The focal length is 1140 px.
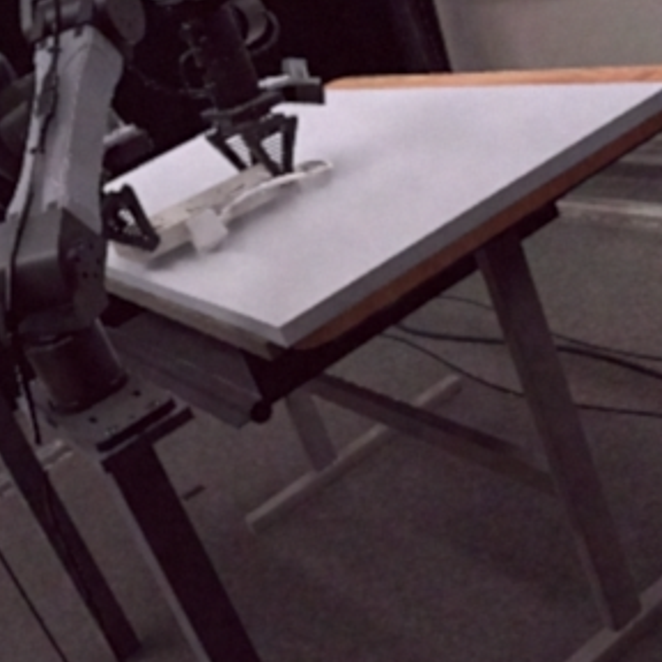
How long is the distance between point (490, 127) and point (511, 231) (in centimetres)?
16.8

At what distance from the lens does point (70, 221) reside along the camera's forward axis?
90.3 cm

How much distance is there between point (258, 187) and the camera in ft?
4.097

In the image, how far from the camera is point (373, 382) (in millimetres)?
2188

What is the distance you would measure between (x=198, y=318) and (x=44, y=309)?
0.755 feet

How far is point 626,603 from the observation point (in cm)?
132.0

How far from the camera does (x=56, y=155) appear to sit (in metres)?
0.938

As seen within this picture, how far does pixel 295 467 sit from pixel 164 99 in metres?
1.138

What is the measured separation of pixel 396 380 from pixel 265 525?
0.441 metres

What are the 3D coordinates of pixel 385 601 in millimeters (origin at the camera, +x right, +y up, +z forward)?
(75, -374, 1589)

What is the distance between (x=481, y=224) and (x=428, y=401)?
3.107 feet

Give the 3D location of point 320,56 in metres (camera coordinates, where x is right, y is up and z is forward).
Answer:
(-0.026, 0.704, 2.912)

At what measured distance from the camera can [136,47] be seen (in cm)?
269.0

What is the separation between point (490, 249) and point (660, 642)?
538 mm

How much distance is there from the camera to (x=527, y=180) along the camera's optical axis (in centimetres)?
108.6

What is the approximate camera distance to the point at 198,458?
2.178 metres

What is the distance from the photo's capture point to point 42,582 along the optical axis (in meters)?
1.984

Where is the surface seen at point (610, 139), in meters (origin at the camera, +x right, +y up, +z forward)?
(0.279, 0.192, 1.132)
